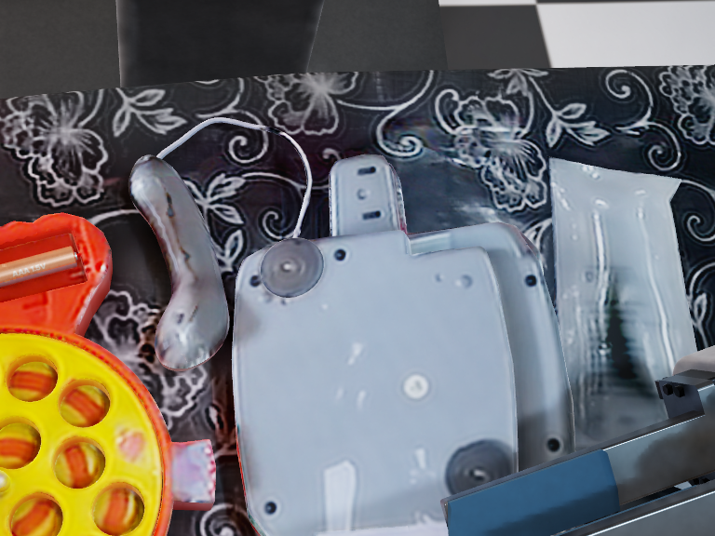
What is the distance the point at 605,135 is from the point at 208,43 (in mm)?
294

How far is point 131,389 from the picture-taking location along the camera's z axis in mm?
464

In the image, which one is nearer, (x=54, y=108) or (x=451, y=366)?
(x=451, y=366)

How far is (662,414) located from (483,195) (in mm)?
147

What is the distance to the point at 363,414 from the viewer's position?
44.5cm

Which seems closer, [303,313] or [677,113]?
[303,313]

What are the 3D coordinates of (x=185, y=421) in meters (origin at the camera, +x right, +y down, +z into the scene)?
(-0.081, 0.072, 0.487)

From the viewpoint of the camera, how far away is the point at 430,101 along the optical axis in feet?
1.90

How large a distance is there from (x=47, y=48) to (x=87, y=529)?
0.77 meters

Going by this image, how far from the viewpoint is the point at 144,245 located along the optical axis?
516 millimetres

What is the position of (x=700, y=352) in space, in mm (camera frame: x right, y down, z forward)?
(122, 30, 369)

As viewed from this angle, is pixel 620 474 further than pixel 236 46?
No

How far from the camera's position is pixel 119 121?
21.22 inches

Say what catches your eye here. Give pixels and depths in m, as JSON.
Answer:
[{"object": "copper-coloured battery", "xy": [60, 262], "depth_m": 0.475}, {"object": "white cord", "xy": [297, 230], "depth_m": 0.499}, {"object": "grey toy handset", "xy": [168, 217], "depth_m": 0.486}]

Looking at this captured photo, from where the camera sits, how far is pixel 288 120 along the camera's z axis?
1.828ft

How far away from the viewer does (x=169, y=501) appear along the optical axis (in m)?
0.45

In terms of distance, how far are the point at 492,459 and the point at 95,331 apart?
0.653 feet

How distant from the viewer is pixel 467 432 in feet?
1.42
